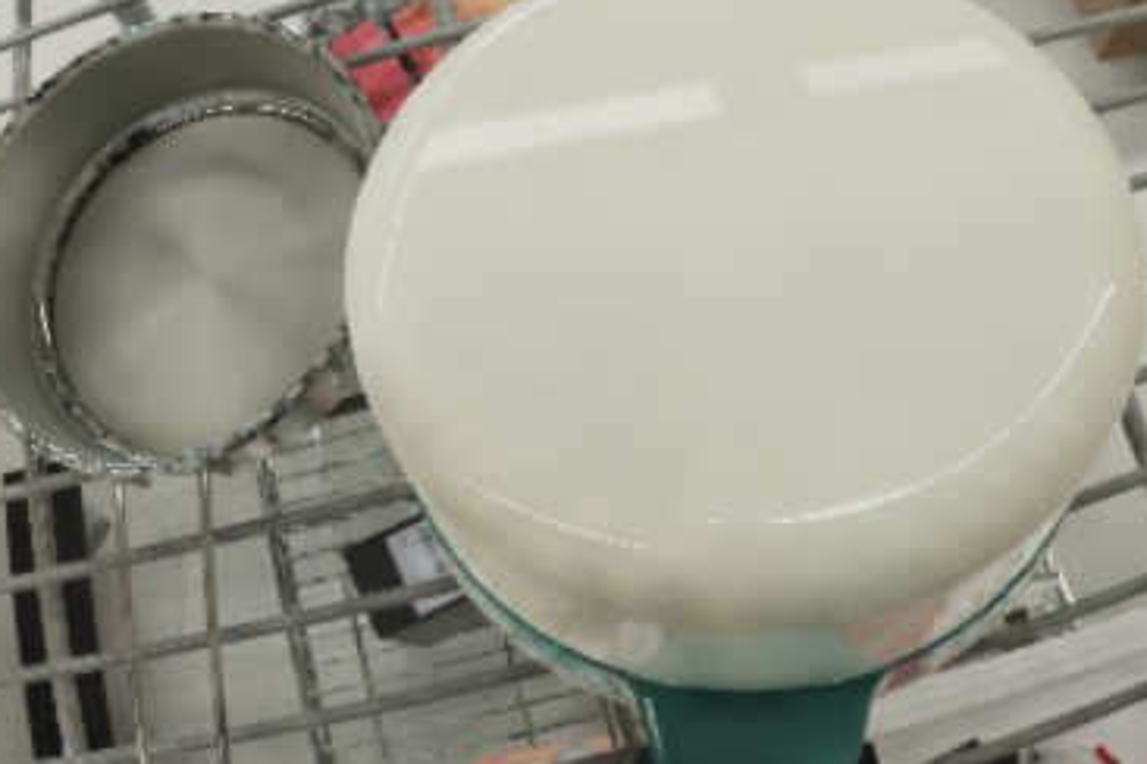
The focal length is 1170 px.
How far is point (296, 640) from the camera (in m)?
0.758
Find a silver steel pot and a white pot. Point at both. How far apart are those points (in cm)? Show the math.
Silver steel pot: at (98, 201), depth ≈ 24.4 cm
White pot: at (791, 239), depth ≈ 16.1 cm
Offset in the image plane ≈ 15.1 cm
Depth offset = 24.4 − 16.1 = 8.3 cm
Total distance = √(offset in the image plane² + depth offset²) = √(15.1² + 8.3²) = 17.2 cm
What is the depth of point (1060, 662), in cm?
58.5
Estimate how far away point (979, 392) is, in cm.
14.7
